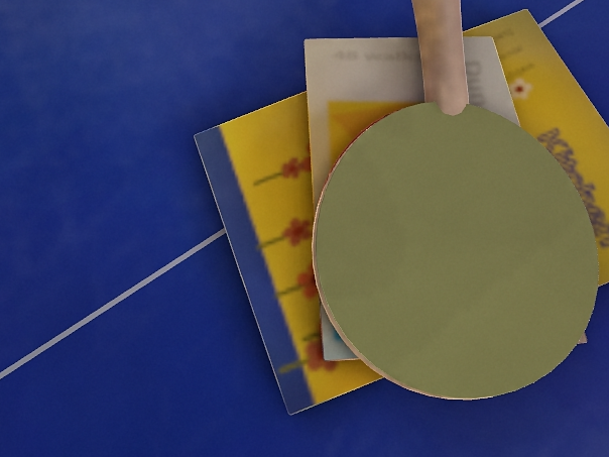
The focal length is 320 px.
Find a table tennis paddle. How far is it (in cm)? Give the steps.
Pixel: (496, 262)
Edge pixels: (312, 264), (538, 142)
Apparent span = sqrt((538 - 312)**2 + (264 - 142)**2) = 257 px
Real span ~ 14.5 cm
Depth = focal length * real span / apparent span = 320 * 14.5 / 257 = 18.1 cm
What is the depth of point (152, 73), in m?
0.254
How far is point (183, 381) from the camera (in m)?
0.202
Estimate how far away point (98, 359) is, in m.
0.206
